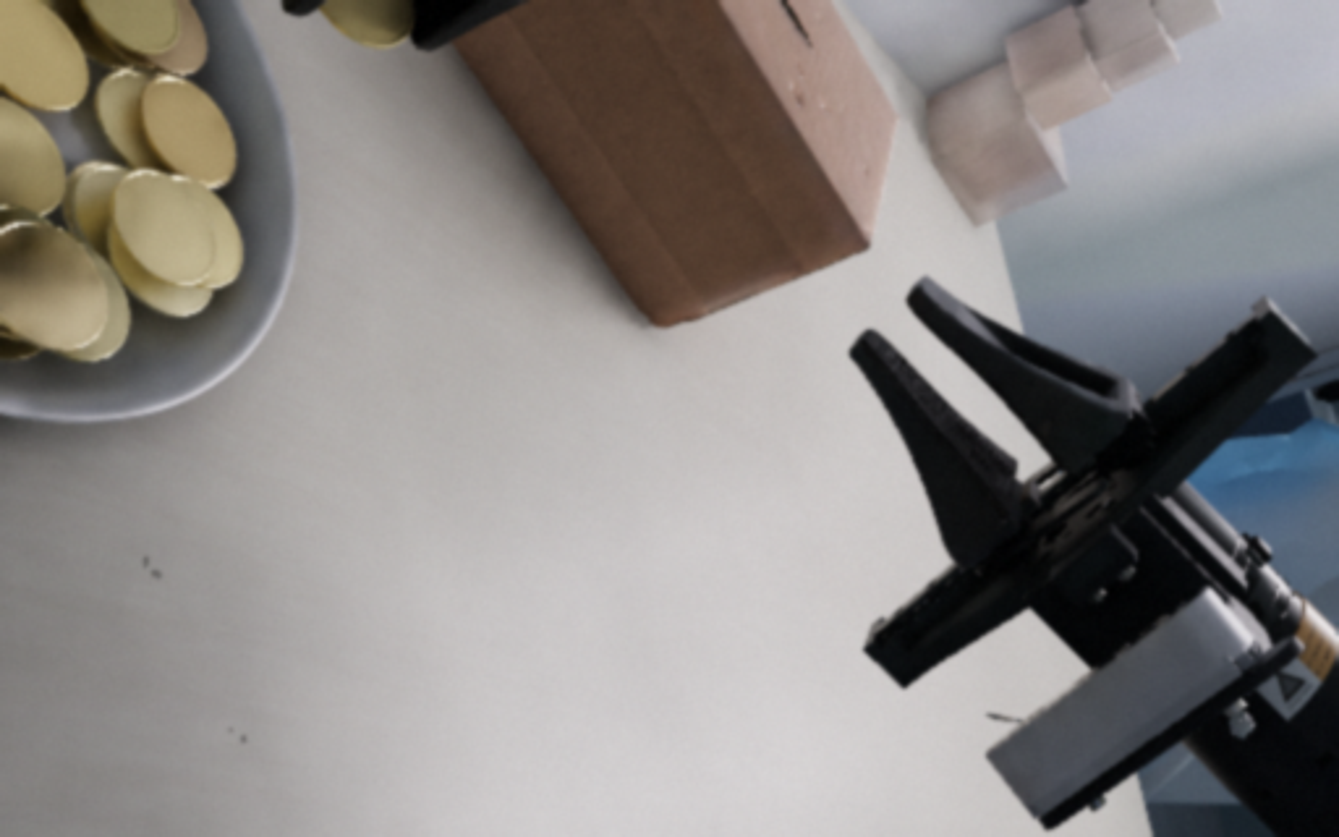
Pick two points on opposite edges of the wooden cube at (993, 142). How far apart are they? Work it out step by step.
Physical span: about 11.0 cm
Opposite edges: (964, 81), (1024, 206)
Span in the image = sqrt((1024 - 964)^2 + (206 - 81)^2) = 139 px
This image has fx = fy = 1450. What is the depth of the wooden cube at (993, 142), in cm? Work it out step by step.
Depth = focal length * physical span / span in the image = 1450 * 11.0 / 139 = 114.7 cm
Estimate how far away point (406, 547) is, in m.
0.45
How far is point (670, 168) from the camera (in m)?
0.59
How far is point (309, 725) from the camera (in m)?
0.40
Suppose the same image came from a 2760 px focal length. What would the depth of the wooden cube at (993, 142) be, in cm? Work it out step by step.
Depth = focal length * physical span / span in the image = 2760 * 11.0 / 139 = 218.4 cm
